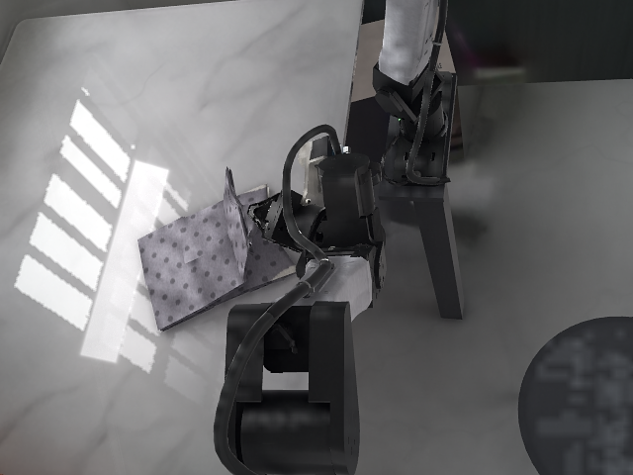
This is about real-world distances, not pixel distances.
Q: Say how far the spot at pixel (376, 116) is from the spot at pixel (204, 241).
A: 77.5 cm
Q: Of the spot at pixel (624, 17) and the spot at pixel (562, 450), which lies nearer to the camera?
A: the spot at pixel (562, 450)
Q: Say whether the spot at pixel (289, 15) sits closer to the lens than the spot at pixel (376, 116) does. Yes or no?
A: yes
